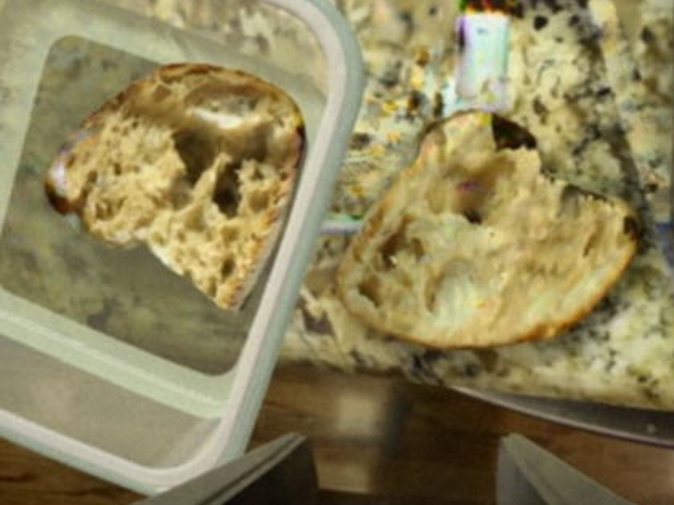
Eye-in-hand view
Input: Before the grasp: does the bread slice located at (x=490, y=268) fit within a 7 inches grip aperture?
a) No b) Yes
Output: b)
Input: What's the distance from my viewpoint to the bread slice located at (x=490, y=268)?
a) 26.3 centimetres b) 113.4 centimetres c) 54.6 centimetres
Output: a)
